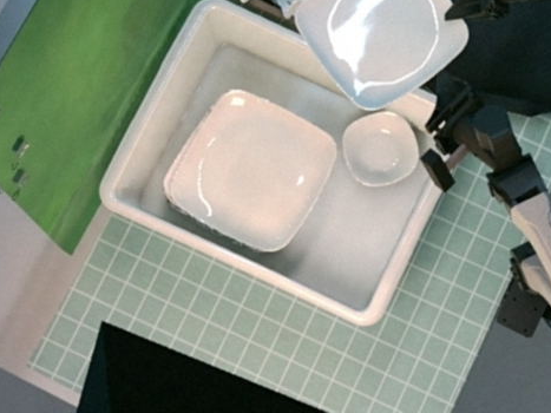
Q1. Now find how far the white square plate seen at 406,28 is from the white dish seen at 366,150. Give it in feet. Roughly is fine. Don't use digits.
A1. one foot

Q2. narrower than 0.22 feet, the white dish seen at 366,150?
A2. no

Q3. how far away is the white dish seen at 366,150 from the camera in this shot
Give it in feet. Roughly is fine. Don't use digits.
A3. twelve feet

